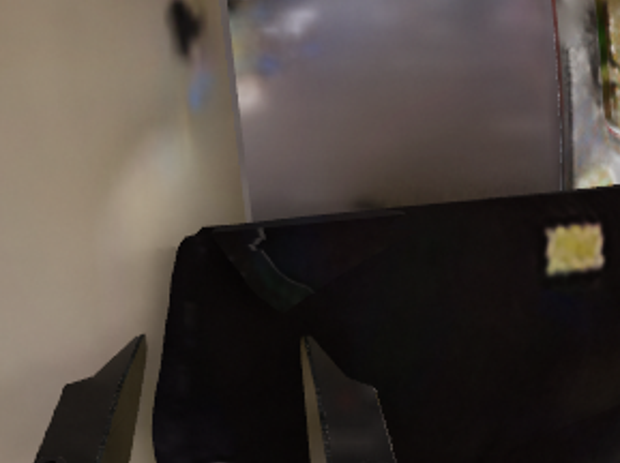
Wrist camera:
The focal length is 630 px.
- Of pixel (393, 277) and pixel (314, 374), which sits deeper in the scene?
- Pixel (393, 277)
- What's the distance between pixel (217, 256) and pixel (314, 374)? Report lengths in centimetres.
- 4.9 centimeters
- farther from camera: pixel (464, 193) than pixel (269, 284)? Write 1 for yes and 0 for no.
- 1
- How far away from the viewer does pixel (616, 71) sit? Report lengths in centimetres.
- 22.4 centimeters
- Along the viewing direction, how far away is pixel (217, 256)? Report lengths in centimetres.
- 17.4 centimeters
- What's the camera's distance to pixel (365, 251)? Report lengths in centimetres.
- 17.9 centimeters
